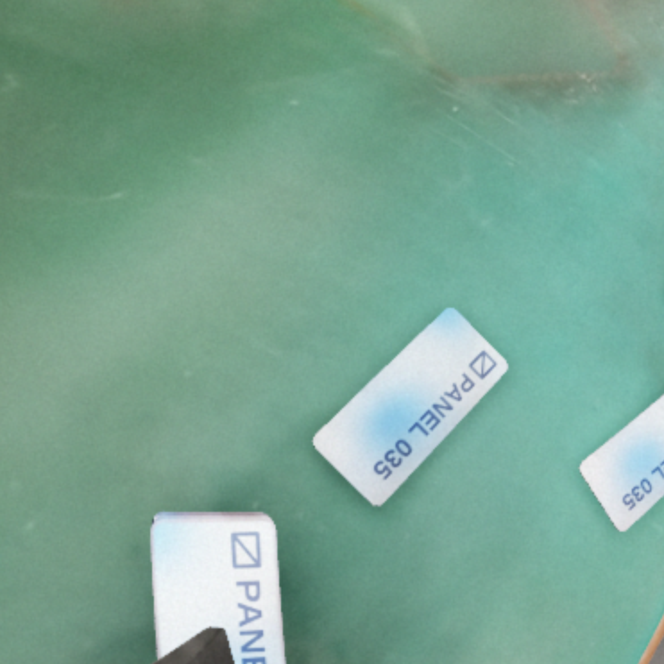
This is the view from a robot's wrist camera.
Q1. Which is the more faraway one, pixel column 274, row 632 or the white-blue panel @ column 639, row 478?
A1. the white-blue panel @ column 639, row 478

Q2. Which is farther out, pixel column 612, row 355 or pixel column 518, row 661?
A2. pixel column 612, row 355

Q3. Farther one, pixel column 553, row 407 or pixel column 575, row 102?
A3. pixel column 575, row 102

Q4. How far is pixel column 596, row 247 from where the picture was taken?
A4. approximately 308mm

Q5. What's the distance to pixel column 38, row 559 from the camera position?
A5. approximately 223mm

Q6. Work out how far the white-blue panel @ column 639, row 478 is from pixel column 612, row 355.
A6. approximately 58mm

